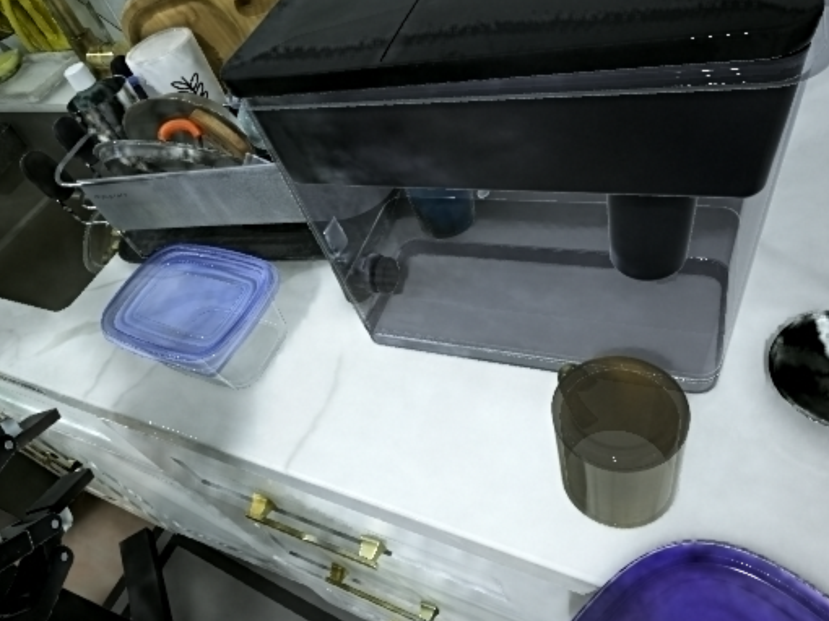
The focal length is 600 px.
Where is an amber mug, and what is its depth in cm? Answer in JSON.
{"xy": [618, 413], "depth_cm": 32.3}
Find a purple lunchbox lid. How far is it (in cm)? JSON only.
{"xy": [182, 296], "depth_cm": 52.5}
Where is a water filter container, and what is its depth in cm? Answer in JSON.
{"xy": [665, 158], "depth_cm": 27.2}
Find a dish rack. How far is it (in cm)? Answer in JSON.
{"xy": [179, 208], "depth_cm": 57.4}
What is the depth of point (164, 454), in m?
0.655
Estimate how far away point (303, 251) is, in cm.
61.4
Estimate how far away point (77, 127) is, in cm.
67.7
